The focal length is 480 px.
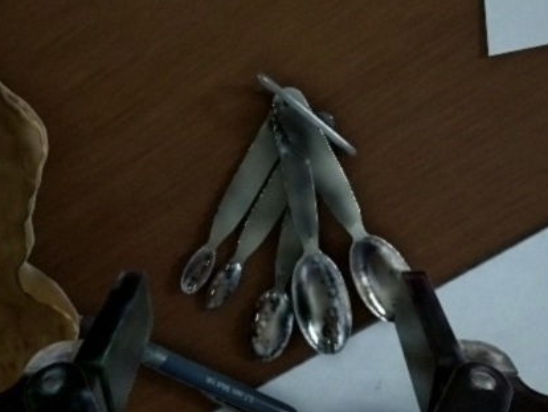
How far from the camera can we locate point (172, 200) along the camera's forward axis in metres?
0.222

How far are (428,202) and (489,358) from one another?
119 millimetres

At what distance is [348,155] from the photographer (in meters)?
0.217

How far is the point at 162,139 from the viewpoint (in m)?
0.213

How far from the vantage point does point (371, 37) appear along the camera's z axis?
7.89 inches

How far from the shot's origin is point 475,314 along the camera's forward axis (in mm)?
242

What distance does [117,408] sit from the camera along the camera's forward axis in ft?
0.396

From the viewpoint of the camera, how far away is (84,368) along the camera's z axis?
112 mm

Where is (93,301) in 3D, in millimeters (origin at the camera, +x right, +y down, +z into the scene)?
(-88, 46, 238)

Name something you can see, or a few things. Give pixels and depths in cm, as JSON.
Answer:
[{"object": "dark blue pen", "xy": [273, 408], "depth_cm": 24.8}]

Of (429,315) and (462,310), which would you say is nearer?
(429,315)

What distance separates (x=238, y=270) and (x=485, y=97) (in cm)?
13.7

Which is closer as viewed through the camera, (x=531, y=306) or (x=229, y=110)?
(x=229, y=110)

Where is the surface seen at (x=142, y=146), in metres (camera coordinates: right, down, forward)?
(-0.058, -0.027, 0.213)

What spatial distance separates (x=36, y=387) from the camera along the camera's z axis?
0.101 meters

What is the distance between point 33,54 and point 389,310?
0.197m

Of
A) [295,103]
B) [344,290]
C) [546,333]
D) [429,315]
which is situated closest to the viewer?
[429,315]

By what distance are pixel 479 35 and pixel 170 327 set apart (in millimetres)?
197
